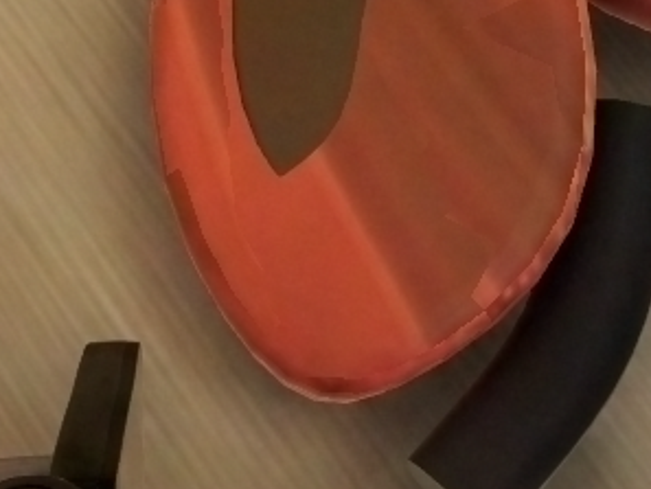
How far back from pixel (544,476) is pixel (645,485) along the optical axis in centimetres?
3.6 cm

For the log: distance between pixel (380,356) and pixel (362,426) in centimetres?
4.1 cm

Pixel (380,356) closer than pixel (110,156)?
yes

How far off is pixel (16,106) from pixel (110,156) in centimetres?
2.0 cm

Which one is closer to the lens, pixel (119,428) or pixel (362,426), in this image?
pixel (119,428)

Pixel (645,485) to pixel (544,476), how far in centimetres?
4.4 cm

Camera-to-pixel (16,106) range in centimetres?
21.6 cm

